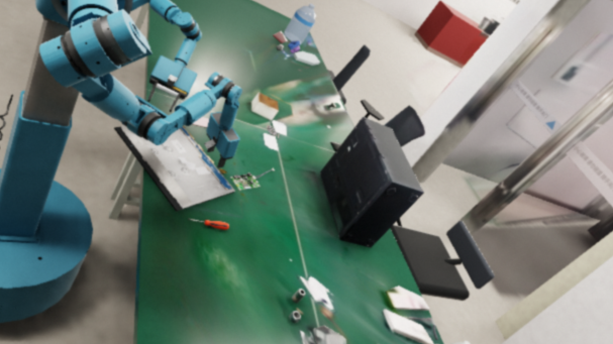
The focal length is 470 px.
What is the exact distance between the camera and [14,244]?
1.69 m

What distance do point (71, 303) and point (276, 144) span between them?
3.602 feet

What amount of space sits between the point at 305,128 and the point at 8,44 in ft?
6.28

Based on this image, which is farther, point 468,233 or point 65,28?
point 468,233

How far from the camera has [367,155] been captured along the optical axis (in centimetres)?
194.4

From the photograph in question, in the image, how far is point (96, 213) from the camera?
2323 millimetres

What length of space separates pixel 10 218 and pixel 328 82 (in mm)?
2036

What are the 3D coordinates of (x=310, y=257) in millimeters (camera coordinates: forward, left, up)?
(1774, -15, -324)

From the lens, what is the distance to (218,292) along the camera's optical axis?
4.719ft

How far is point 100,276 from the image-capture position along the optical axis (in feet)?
6.87

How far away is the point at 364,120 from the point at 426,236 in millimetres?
1163

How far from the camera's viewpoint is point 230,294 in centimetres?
145.7

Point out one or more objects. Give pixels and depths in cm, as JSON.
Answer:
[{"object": "white rectangular block", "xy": [411, 328], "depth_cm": 175.7}, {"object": "silver lcd panel", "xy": [170, 169], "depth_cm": 169.4}, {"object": "green circuit board", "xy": [243, 182], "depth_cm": 188.0}, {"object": "black computer equipment", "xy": [360, 210], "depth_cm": 188.3}, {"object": "water bottle", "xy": [304, 25], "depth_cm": 321.3}]

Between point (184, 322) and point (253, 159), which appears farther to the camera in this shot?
point (253, 159)

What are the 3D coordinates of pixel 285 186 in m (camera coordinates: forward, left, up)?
(2.017, 0.091, -0.061)

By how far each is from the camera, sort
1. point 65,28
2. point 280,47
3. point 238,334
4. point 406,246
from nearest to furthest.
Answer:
point 65,28 → point 238,334 → point 406,246 → point 280,47

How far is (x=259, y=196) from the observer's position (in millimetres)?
1873

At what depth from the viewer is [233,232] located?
1654mm
